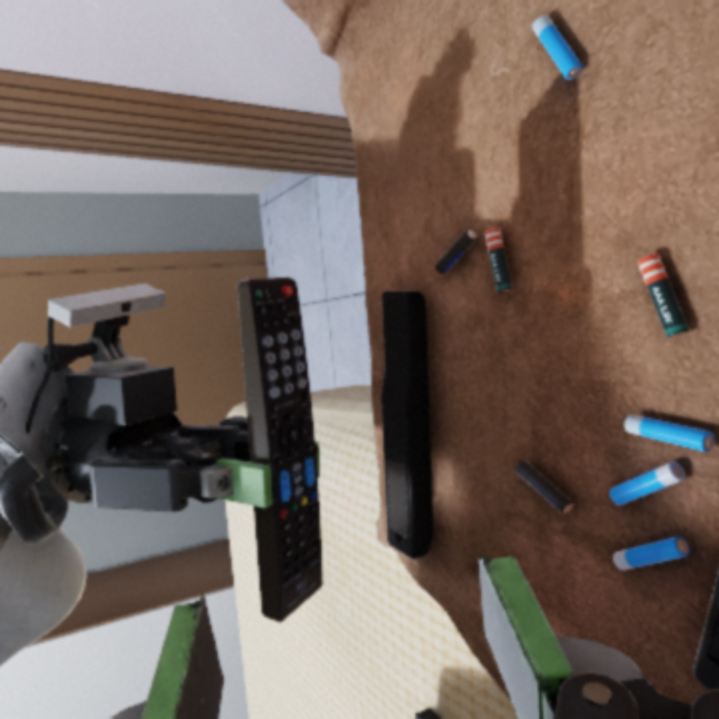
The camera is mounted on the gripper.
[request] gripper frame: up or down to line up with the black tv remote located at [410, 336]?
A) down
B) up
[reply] A) down
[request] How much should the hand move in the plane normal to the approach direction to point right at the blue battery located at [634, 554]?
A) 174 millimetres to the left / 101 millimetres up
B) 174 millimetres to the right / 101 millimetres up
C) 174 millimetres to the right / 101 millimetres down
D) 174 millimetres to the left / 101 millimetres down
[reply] C) 174 millimetres to the right / 101 millimetres down
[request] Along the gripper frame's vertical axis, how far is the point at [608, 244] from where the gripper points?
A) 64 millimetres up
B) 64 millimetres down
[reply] A) 64 millimetres up
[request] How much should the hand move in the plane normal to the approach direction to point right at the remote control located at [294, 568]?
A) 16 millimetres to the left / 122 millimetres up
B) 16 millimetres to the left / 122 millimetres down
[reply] B) 16 millimetres to the left / 122 millimetres down
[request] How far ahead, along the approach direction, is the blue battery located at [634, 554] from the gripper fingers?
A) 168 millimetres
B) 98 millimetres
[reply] A) 168 millimetres
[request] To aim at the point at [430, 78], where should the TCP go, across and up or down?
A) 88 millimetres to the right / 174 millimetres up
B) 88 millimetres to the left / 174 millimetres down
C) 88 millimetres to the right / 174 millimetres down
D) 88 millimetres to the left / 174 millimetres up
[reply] A) 88 millimetres to the right / 174 millimetres up
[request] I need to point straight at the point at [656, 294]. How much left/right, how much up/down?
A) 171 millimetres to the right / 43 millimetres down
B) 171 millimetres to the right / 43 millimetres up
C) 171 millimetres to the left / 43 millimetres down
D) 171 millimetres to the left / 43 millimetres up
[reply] B) 171 millimetres to the right / 43 millimetres up
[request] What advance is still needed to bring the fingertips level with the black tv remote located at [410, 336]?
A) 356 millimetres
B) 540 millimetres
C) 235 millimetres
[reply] A) 356 millimetres
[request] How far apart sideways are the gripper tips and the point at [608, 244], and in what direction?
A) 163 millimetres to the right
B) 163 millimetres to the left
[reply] A) 163 millimetres to the right
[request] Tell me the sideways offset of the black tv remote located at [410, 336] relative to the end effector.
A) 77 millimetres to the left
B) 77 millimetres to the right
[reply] B) 77 millimetres to the right
